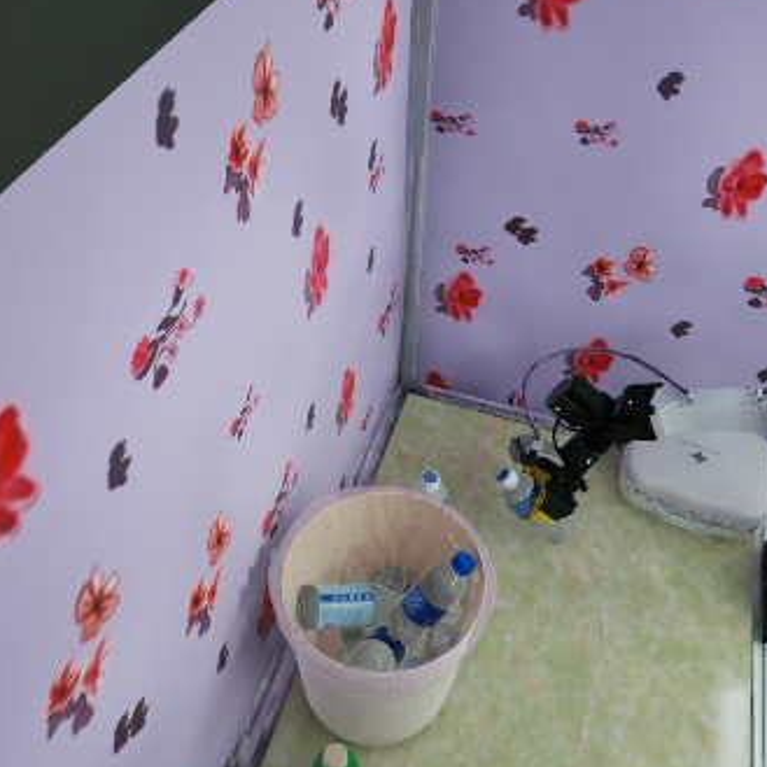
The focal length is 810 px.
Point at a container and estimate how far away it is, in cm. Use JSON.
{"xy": [311, 556], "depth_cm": 108.6}
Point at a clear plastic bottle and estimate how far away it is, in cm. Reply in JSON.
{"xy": [523, 502], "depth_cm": 128.8}
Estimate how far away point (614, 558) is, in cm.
142.1
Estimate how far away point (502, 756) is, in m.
1.180
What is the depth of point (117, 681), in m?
0.720
